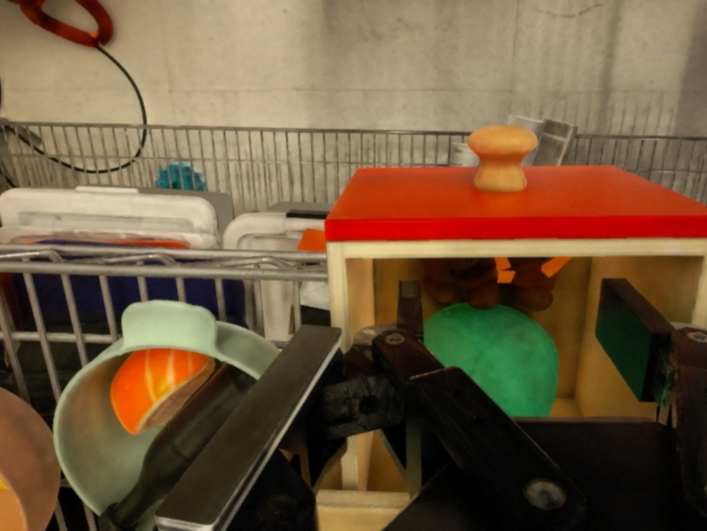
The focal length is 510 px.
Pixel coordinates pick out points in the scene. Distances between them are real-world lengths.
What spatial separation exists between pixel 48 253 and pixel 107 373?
7.8 cm

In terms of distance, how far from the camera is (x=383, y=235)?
144mm

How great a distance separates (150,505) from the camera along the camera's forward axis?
0.810 feet

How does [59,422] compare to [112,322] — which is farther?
[112,322]

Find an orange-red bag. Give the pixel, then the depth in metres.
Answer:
[104,35], 0.917 metres

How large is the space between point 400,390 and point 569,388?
0.585 ft

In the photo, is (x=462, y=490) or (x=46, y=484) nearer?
(x=462, y=490)

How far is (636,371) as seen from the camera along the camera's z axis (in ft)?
0.43

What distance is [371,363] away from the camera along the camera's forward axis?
124mm

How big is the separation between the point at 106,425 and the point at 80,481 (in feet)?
0.09

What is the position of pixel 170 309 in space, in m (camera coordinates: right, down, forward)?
(-0.073, 0.018, 0.211)

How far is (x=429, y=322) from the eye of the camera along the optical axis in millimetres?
219

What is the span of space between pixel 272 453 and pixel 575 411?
20.1 cm

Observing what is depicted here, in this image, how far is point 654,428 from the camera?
9.2 centimetres

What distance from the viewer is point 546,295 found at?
196 mm

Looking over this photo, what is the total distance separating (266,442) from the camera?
0.283ft

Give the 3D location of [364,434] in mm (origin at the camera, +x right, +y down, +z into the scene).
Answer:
(5, 65, 197)

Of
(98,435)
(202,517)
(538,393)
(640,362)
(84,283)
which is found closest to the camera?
(202,517)
